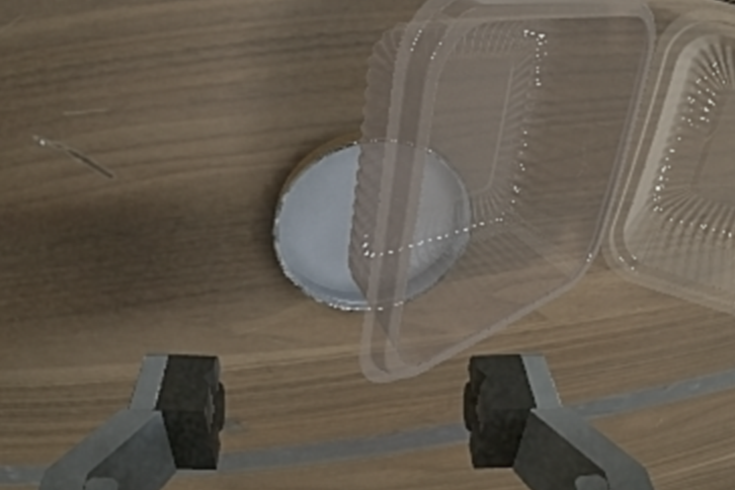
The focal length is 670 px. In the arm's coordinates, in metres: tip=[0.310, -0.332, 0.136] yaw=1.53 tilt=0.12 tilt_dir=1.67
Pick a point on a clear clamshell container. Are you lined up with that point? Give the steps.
Clear clamshell container: at (470, 233)
Where the gripper would land: (294, 109)
Offset right in the picture ≈ 0.072 m
Offset up in the picture ≈ -0.052 m
Picture right, in the arm's axes = (cos(yaw), sin(yaw)) = (cos(1.53), sin(1.53)) = (0.041, 0.999)
Picture up, in the arm's axes = (-sin(yaw), cos(yaw)) = (-0.999, 0.041)
Move = offset right × picture right + offset up × picture up = 0.072 × (0.041, 0.999) + (-0.052) × (-0.999, 0.041) = (0.055, 0.070) m
New position = tip + move = (0.310, -0.332) + (0.055, 0.070) = (0.365, -0.262) m
Distance to move = √(0.055² + 0.070²) = 0.089 m
Lined up (within 0.02 m)? 0.089 ≥ 0.02, so no
